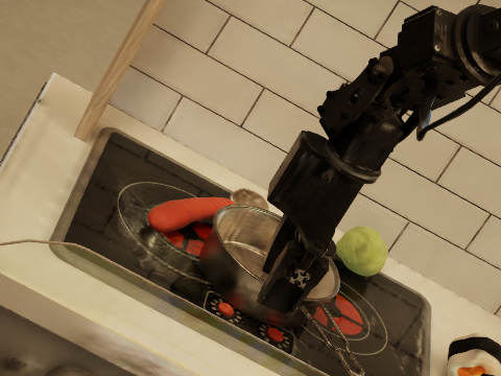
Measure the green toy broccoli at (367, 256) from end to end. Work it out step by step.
True span ≈ 3.8 cm
Edge pixels: (348, 230), (378, 272)
Apparent span = √((378 − 348)² + (272 − 230)²) = 52 px
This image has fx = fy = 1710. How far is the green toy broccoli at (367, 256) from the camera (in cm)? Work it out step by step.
Depth = focal length × true span ÷ apparent span = 1710 × 3.8 ÷ 52 = 125.0 cm
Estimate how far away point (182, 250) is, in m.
1.158
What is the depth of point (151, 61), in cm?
126.7
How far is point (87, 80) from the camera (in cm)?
287.0
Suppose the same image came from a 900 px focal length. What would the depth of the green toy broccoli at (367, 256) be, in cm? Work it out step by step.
Depth = focal length × true span ÷ apparent span = 900 × 3.8 ÷ 52 = 65.8 cm
